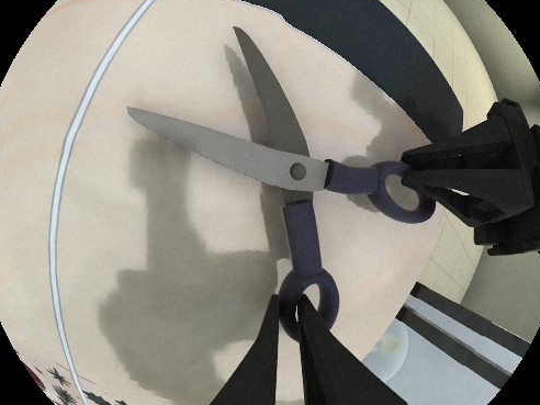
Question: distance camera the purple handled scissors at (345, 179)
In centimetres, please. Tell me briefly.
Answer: Around 9.2 cm.

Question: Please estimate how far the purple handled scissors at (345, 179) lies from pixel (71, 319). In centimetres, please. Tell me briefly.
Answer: About 22.2 cm apart.

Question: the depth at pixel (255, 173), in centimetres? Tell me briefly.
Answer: It's 8.6 cm away.

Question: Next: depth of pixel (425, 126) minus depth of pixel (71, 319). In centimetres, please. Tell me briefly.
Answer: Roughly 6.7 cm farther from the camera.

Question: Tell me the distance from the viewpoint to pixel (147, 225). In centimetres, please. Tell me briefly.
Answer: Depth: 10.1 cm.

